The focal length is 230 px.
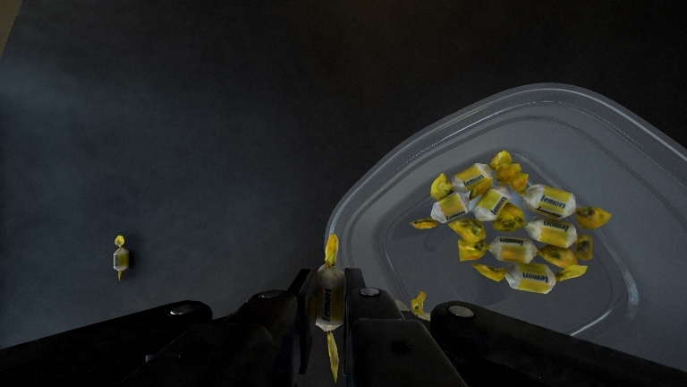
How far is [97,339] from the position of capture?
39mm

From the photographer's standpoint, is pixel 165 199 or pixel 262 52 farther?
pixel 165 199

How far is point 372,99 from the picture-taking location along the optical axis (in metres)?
0.20

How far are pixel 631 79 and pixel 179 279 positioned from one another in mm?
405

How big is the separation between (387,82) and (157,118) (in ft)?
0.90

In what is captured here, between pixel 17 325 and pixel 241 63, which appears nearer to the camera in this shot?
pixel 241 63

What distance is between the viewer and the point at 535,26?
0.532 ft

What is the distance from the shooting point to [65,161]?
0.34 meters

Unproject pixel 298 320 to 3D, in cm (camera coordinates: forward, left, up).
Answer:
(6.2, 1.2, -3.4)

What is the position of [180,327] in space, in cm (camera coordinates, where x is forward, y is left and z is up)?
(4.6, 3.2, -2.6)

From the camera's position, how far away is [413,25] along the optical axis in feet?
0.62

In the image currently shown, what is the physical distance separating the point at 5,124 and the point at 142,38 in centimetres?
35.5

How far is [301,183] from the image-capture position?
21.2 cm

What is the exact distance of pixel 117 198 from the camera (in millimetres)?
294

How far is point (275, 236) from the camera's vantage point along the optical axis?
0.22 metres

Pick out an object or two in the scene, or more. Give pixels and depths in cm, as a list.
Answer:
- sweet [334,288]: 9.6 cm

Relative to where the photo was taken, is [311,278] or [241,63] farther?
[241,63]

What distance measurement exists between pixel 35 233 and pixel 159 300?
11.08 inches
